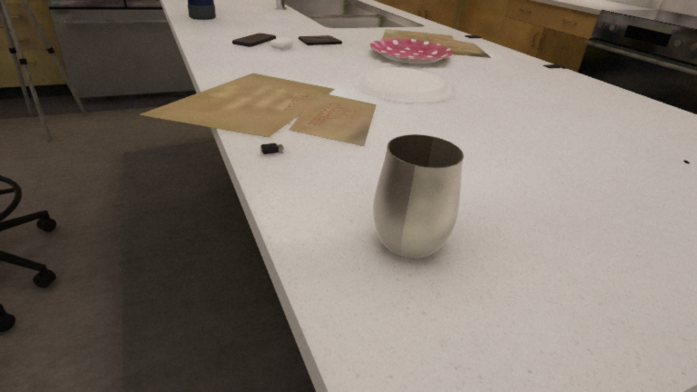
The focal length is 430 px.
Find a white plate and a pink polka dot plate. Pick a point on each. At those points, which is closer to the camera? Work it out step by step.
White plate: at (420, 81), depth ≈ 92.8 cm
Pink polka dot plate: at (412, 49), depth ≈ 124.6 cm
Depths: 92.8 < 124.6
Closer to the camera: white plate
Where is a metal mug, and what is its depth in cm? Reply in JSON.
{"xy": [407, 178], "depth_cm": 39.2}
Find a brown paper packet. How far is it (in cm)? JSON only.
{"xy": [233, 98], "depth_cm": 80.5}
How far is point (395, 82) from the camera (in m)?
0.910
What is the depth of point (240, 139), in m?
0.665
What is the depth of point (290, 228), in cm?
47.8
